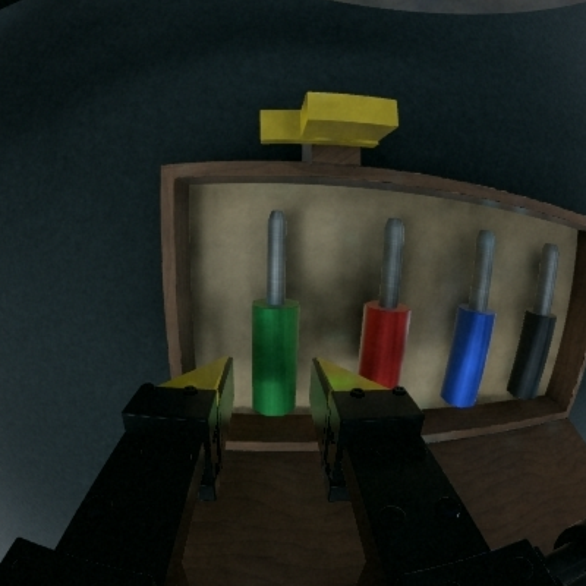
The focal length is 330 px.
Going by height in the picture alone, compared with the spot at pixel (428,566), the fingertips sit higher.
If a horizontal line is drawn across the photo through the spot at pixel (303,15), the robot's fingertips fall below it.
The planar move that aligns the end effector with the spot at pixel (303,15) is 1.5 cm to the right and 15.9 cm up.
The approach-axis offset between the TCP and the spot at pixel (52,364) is 2.3 cm.
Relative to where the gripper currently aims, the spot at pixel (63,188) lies 9.6 cm to the left and 8.1 cm up.
